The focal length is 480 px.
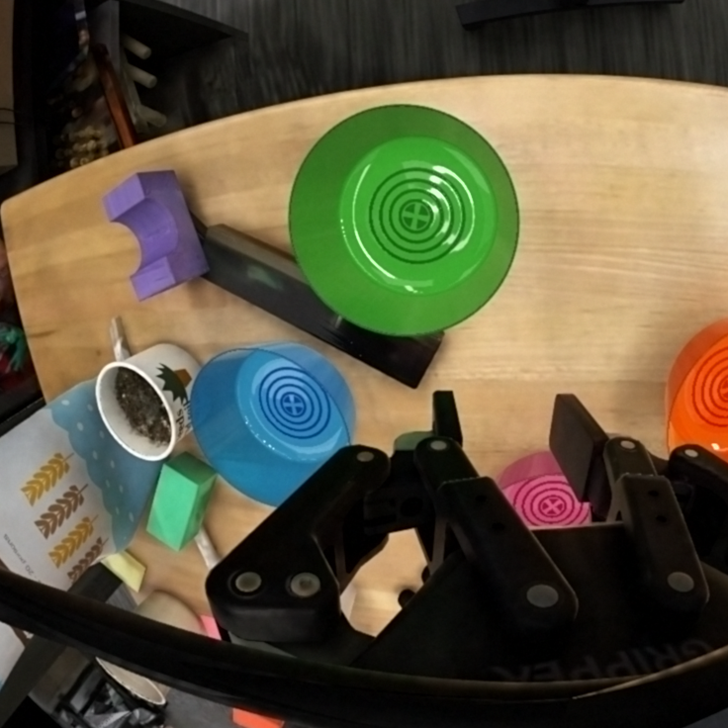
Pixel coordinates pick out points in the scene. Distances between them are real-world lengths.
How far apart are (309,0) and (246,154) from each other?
4.025 feet

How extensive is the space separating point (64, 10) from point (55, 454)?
2.878 feet

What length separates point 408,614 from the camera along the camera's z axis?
7.0 centimetres

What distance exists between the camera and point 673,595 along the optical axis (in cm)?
5.8

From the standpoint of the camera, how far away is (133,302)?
1.187 feet

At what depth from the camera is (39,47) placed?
1.939ft

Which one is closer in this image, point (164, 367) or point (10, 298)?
point (164, 367)

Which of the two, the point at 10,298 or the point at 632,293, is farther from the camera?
the point at 10,298

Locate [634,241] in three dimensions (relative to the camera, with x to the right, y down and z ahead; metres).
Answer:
(0.154, -0.072, 0.238)

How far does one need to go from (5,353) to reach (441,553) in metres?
0.838

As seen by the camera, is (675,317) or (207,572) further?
(207,572)

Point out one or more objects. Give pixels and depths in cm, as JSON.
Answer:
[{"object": "purple block", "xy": [158, 241], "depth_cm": 29.2}, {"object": "green block", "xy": [179, 515], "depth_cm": 37.2}, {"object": "blue bowl", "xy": [301, 396], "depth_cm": 34.0}, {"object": "green bowl", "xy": [415, 177], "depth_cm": 26.2}]

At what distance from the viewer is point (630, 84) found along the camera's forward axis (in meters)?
0.206

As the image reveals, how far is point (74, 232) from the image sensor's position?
35.7 cm

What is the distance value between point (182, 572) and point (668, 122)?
60.1 cm

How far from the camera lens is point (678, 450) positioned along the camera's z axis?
108 millimetres

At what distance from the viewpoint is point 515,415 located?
0.982 ft

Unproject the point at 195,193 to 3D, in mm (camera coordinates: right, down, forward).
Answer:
(-120, -120, 310)
